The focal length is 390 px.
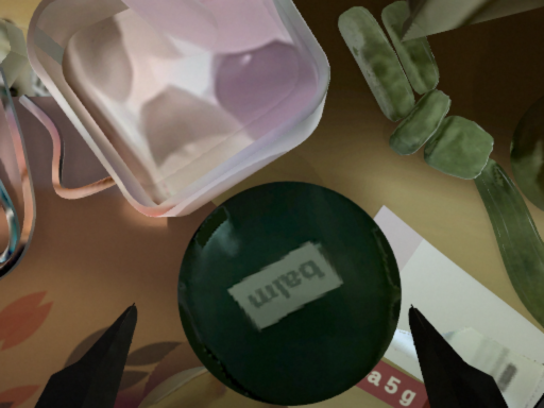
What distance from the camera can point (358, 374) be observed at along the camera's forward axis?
0.140 metres

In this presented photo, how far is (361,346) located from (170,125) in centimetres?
11.5

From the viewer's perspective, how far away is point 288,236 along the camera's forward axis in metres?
0.141

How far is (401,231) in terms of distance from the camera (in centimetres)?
19.7

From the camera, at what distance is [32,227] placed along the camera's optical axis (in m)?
0.185

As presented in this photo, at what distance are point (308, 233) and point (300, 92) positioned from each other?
59 millimetres

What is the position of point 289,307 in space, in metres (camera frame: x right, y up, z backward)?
(0.006, -0.037, -0.141)

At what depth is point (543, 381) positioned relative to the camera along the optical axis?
177mm

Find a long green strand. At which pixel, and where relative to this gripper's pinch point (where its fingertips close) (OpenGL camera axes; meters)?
(523, 264), offset (0.123, 0.004, -0.039)

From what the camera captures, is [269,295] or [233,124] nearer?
[269,295]

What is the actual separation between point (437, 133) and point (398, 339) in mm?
102

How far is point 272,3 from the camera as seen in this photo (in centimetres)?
15.4

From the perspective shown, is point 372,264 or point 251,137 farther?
point 251,137

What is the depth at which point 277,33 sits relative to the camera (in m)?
0.161

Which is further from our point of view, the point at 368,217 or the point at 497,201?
the point at 497,201

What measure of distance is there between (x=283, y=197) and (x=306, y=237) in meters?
0.017

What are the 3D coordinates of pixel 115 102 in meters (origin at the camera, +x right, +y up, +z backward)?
(-0.066, 0.042, -0.165)

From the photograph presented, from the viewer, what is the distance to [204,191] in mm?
159
